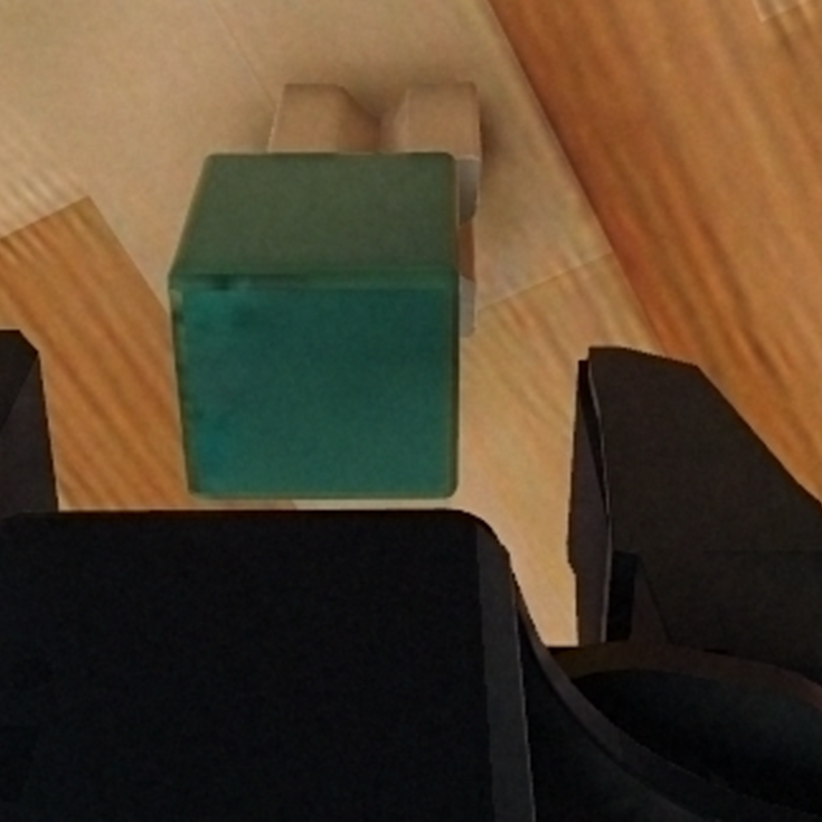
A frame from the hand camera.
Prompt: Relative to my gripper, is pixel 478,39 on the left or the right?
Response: To center on pixel 478,39, the arm must translate right.

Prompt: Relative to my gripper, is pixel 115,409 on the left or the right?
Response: To center on pixel 115,409, the arm must translate left.

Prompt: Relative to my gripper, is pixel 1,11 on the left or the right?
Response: To center on pixel 1,11, the arm must translate left.

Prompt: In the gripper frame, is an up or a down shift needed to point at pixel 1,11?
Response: To aim directly at pixel 1,11, the end effector must shift, in its own frame, up.

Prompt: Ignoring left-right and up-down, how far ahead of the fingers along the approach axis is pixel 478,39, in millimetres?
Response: In the gripper's forward direction, the gap from the tips to pixel 478,39 measures 62 millimetres.

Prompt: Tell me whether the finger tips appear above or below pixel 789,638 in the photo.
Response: In the photo, the finger tips are above pixel 789,638.

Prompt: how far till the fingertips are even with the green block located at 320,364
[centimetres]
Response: Along the gripper's pointing direction, the green block located at 320,364 lies ahead of the fingertips by 0.6 centimetres.

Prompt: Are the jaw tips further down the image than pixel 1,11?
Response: Yes.

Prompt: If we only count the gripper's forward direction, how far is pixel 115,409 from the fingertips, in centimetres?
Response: Ignoring sideways offset, pixel 115,409 is ahead of the fingertips along the approach axis by 6.3 centimetres.

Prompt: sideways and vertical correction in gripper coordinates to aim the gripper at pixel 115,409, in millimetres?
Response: Aligning the claw with pixel 115,409 in the end effector's frame takes 33 millimetres left and 36 millimetres down.

